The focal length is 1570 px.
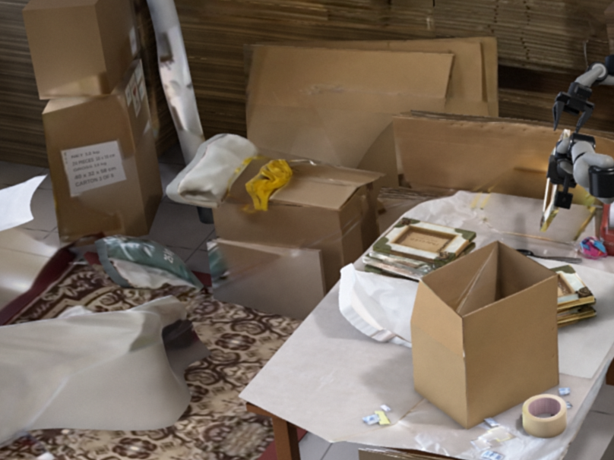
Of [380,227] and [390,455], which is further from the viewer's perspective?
[380,227]

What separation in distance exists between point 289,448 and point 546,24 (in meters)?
1.83

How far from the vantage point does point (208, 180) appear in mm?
5160

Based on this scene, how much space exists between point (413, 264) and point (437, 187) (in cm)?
66.3

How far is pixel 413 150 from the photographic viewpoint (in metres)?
4.83

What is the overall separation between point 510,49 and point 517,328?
174.7cm

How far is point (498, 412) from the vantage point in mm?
3796

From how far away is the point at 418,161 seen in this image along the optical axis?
4.87 m

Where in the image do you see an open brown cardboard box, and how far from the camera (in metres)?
(470, 326), 3.629 metres

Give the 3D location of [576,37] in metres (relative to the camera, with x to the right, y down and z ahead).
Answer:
(0.871, -0.623, 5.069)

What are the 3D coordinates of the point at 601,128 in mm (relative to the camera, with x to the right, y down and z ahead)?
(972, -335, 5171)

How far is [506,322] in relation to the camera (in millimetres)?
3686

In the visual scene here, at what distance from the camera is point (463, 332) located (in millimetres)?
3624

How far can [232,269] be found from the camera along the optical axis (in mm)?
5264

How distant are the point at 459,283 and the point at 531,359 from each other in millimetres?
257

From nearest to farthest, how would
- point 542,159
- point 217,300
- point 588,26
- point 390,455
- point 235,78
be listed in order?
1. point 390,455
2. point 542,159
3. point 588,26
4. point 217,300
5. point 235,78

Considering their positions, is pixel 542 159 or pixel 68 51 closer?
pixel 542 159

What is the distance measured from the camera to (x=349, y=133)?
538.5cm

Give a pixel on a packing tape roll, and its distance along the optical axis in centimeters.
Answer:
(533, 430), 369.7 centimeters
